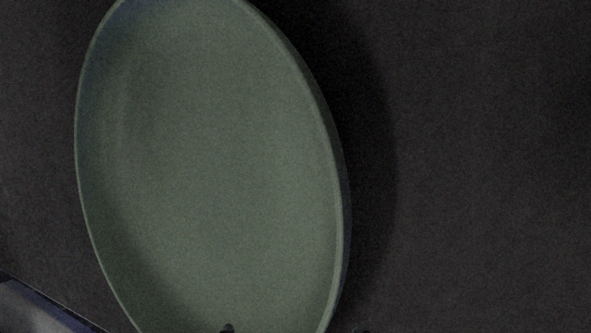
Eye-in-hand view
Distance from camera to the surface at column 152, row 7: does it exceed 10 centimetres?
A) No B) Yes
B
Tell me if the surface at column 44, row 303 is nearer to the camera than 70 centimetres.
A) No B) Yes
B
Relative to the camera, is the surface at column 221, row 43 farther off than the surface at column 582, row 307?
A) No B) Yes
B
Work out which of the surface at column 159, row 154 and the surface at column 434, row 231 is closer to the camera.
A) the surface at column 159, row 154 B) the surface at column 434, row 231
B
